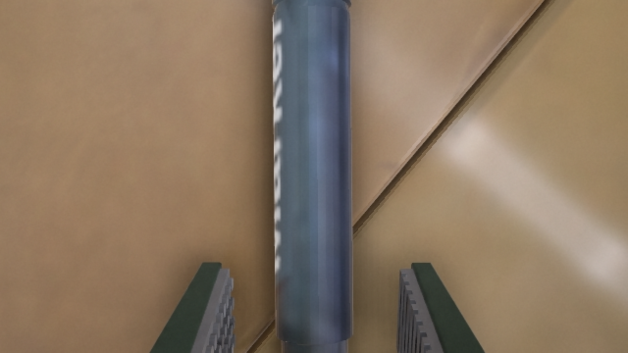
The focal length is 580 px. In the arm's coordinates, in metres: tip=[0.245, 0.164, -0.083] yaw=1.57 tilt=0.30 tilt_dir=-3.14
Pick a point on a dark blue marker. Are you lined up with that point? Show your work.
Dark blue marker: at (311, 155)
Going straight down, the gripper lands at: (316, 297)
Gap right in the picture ≈ -0.001 m
Gap up in the picture ≈ 0.038 m
Picture right, in the arm's axes = (cos(yaw), sin(yaw)) = (cos(1.57), sin(1.57)) = (0.001, 1.000)
Picture up, in the arm's axes = (-sin(yaw), cos(yaw)) = (-1.000, 0.001)
Move = gap right × picture right + gap up × picture up = -0.001 × (0.001, 1.000) + 0.038 × (-1.000, 0.001) = (-0.038, -0.001) m
New position = tip + move = (0.245, 0.164) + (-0.038, -0.001) = (0.207, 0.163) m
Length of the move = √((-0.038)² + (-0.001)²) = 0.038 m
Lined up (within 0.02 m)? 0.038 ≥ 0.02, so no
